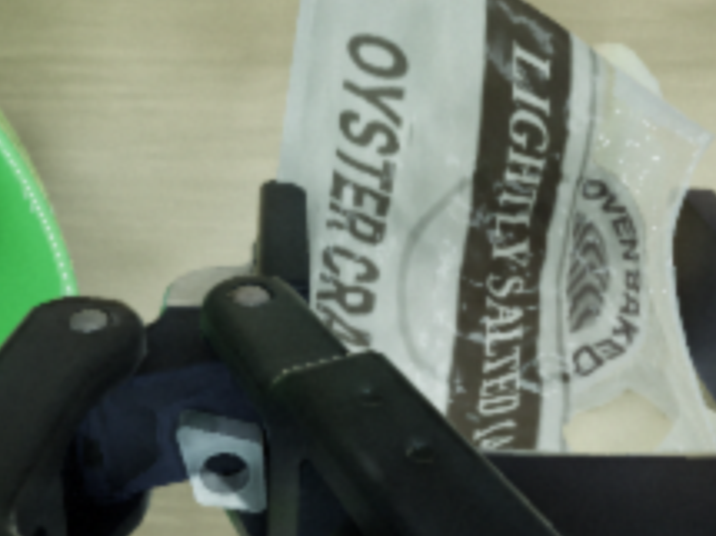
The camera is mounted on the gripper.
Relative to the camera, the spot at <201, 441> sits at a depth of 5 inches.
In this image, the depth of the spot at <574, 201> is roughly 6 inches.
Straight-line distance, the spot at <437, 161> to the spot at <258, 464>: 2 inches.
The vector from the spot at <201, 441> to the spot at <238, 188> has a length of 5 inches.
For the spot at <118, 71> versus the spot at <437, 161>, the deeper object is the spot at <118, 71>.
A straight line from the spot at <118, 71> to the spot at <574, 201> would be 5 inches long.
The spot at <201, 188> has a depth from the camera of 10 inches.
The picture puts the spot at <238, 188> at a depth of 10 inches.
